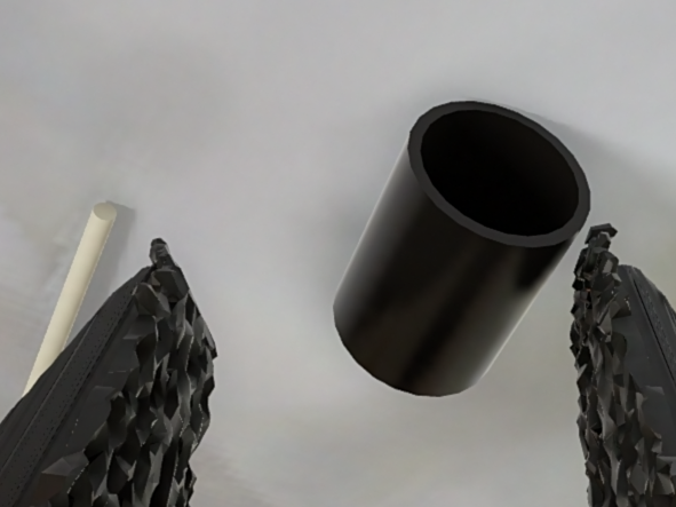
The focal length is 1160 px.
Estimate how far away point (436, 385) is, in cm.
11.4
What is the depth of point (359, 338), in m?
0.114
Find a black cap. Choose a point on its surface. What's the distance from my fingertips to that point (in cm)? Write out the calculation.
Where the fingertips would meet: pixel (392, 294), depth ≈ 11.2 cm
Black cap: pixel (476, 235), depth ≈ 9.9 cm
Ahead = object depth - fingertip depth = 9.9 - 11.2 = -1.3 cm
Right of the fingertips ≈ 0.8 cm
Down from the fingertips ≈ -0.6 cm
Distance = sqrt(ahead^2 + right^2 + down^2) = sqrt((-1.3)^2 + 0.8^2 + (-0.6)^2) = 1.6 cm
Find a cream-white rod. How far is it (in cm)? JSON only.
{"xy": [93, 238], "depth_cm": 12.0}
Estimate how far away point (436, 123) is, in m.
0.108
